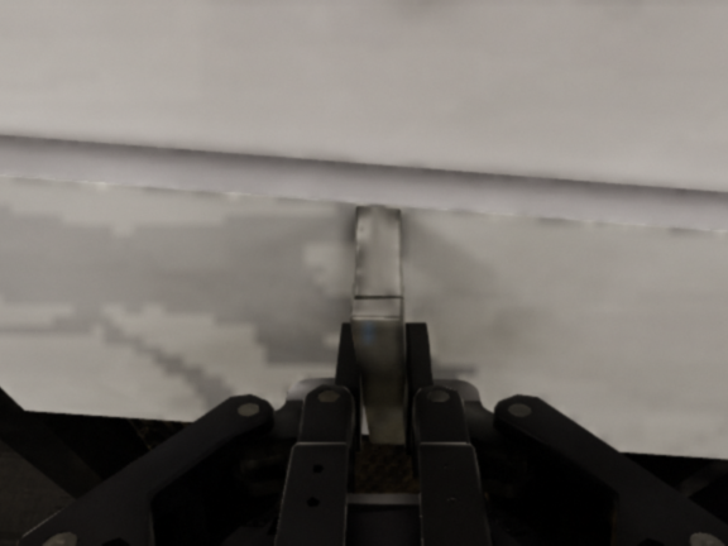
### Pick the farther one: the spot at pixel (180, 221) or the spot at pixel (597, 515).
spot at pixel (180, 221)

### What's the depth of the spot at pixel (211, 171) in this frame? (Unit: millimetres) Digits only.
167

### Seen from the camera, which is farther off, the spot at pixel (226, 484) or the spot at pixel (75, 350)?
spot at pixel (75, 350)

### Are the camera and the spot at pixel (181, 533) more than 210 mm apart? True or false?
false

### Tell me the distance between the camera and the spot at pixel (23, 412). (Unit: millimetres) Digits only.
317

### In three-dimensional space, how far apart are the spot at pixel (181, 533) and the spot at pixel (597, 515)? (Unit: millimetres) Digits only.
90

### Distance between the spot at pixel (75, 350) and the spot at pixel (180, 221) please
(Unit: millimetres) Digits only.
101

